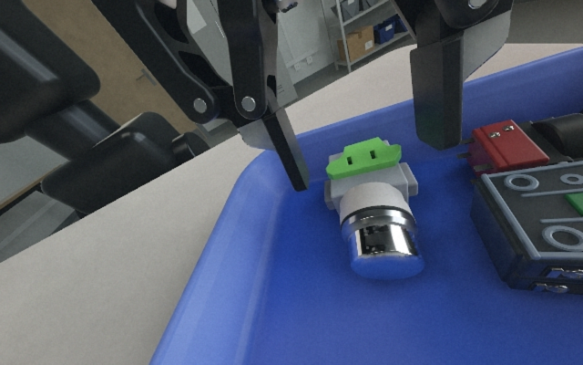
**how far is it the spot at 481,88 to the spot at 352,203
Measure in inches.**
3.7 inches.

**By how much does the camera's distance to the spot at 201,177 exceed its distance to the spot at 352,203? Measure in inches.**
6.3 inches.

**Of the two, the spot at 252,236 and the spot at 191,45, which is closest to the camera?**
The spot at 191,45.

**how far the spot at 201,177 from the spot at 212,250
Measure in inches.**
6.8 inches.

